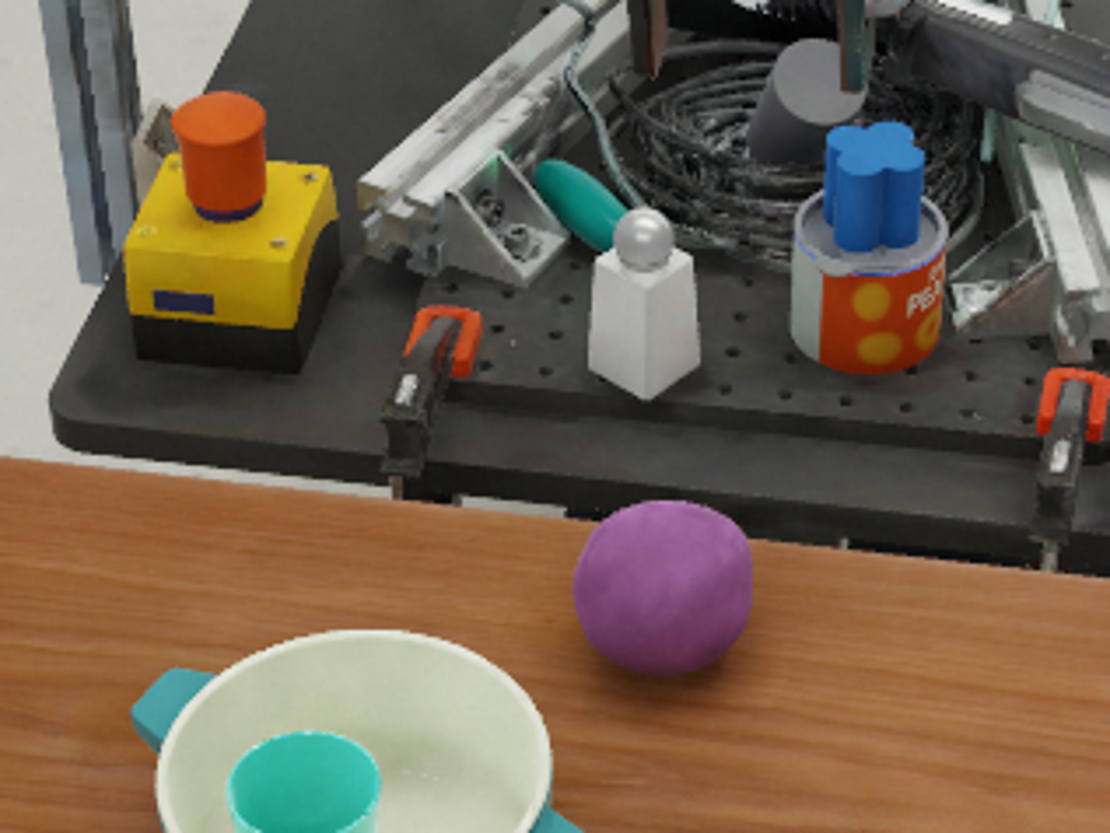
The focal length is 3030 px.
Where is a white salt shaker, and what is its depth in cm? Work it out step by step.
Location: (656, 344)
Opposite edges: (644, 206), (644, 399)
Size in pixels = 399 - 206 = 193 px
Real size: about 8.3 cm
Depth = focal length * real size / size in pixels = 3030 * 8.3 / 193 = 130.3 cm
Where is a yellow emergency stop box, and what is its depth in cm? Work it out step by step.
Location: (253, 302)
Opposite edges: (140, 208), (336, 281)
Size in pixels = sqrt((336 - 140)^2 + (281 - 208)^2) = 209 px
Real size: about 9.3 cm
Depth = focal length * real size / size in pixels = 3030 * 9.3 / 209 = 134.8 cm
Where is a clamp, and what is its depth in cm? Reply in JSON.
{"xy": [435, 334], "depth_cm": 125.0}
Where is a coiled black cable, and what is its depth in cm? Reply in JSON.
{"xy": [705, 134], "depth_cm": 139.1}
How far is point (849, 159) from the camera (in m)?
1.242
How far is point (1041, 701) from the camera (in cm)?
108.9
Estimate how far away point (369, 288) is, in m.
1.330
